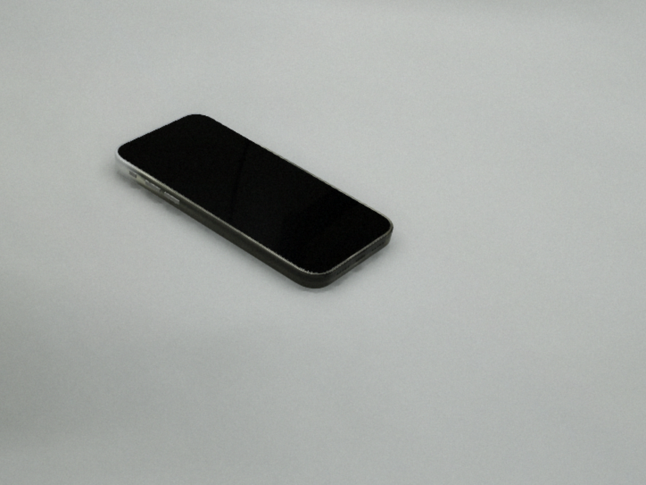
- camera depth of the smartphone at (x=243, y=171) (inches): 24.6
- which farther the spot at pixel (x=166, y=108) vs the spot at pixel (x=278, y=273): spot at pixel (x=166, y=108)
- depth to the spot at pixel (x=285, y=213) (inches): 23.5
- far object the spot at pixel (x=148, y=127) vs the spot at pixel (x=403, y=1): spot at pixel (x=403, y=1)
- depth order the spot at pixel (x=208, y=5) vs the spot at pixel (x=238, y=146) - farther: spot at pixel (x=208, y=5)
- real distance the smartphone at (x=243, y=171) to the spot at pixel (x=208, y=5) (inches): 8.9
